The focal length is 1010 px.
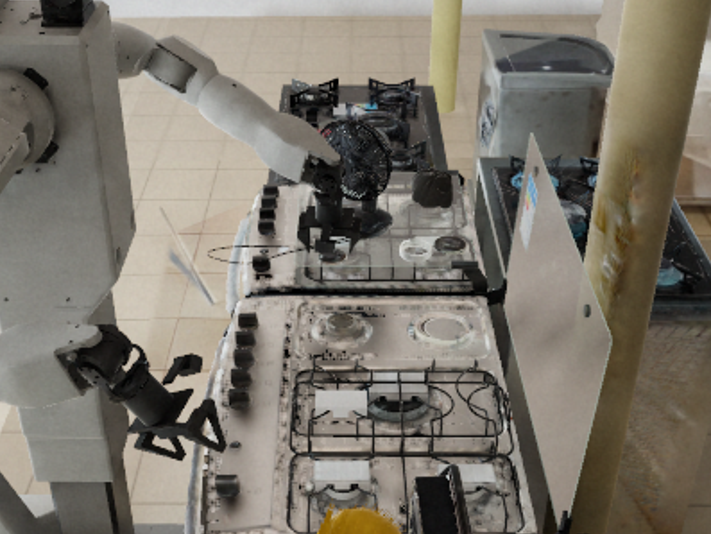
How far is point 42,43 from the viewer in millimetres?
1461

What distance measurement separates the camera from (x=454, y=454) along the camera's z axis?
5.872ft

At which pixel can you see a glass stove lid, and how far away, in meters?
(556, 357), 1.721 meters

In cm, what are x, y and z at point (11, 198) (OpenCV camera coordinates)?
(-54.3, -10.9, 159.4)

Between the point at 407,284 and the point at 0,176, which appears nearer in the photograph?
the point at 0,176

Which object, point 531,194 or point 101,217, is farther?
point 531,194

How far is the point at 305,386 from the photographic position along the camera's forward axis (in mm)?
1949

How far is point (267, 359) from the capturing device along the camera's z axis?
201.0cm

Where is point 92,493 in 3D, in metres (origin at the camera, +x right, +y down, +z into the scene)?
(-0.517, 0.445, 1.979)

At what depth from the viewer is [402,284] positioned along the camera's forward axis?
2.251 m

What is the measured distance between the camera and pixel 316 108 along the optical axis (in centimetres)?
313.5

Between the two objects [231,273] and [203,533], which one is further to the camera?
[231,273]

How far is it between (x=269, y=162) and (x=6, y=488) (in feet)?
2.842

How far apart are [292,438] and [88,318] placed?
41.8 cm

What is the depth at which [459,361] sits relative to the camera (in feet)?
6.607

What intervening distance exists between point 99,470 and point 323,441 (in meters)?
0.449

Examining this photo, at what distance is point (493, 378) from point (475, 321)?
0.201 meters

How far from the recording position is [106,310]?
1856 mm
